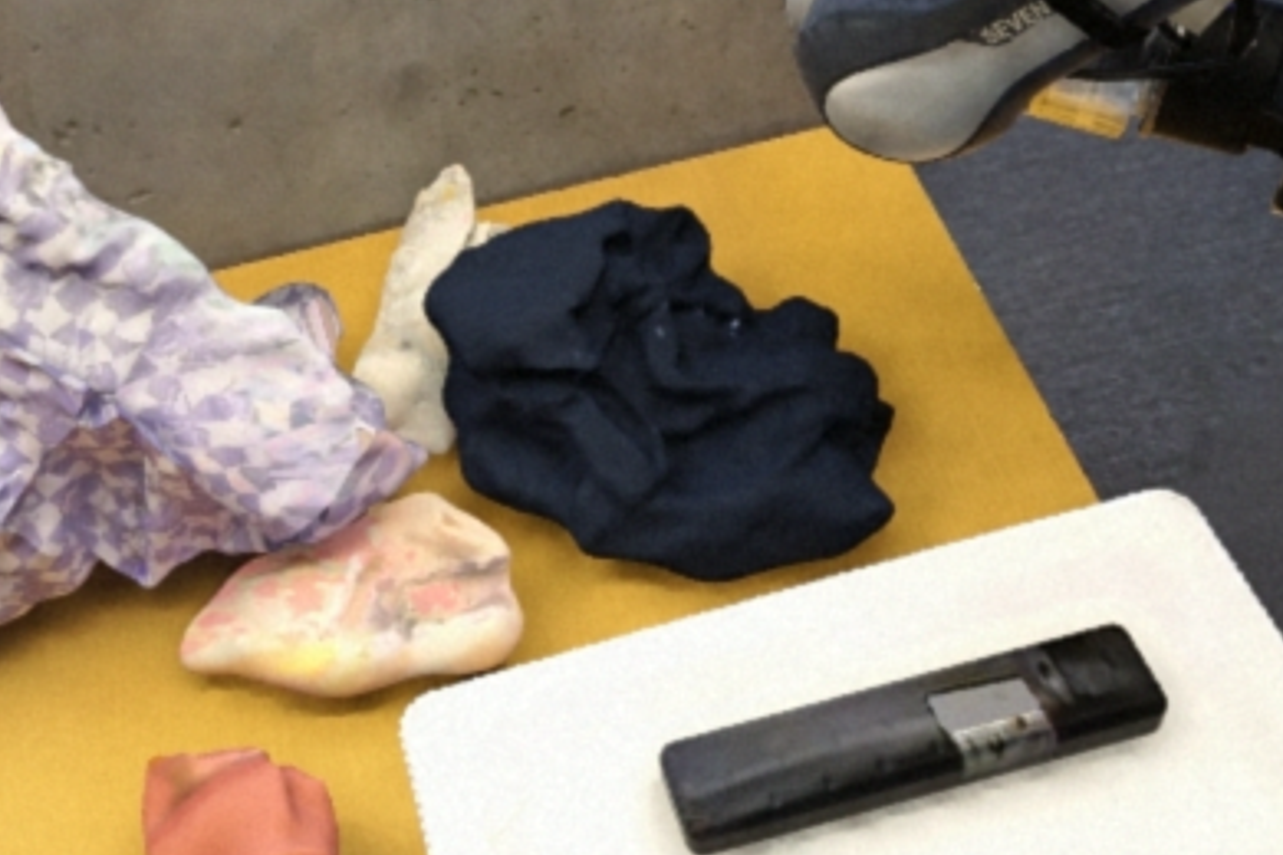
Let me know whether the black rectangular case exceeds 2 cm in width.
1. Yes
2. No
1. Yes
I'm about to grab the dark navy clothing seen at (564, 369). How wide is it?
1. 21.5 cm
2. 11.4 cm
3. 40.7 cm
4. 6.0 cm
1. 21.5 cm
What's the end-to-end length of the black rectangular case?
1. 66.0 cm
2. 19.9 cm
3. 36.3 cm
2. 19.9 cm
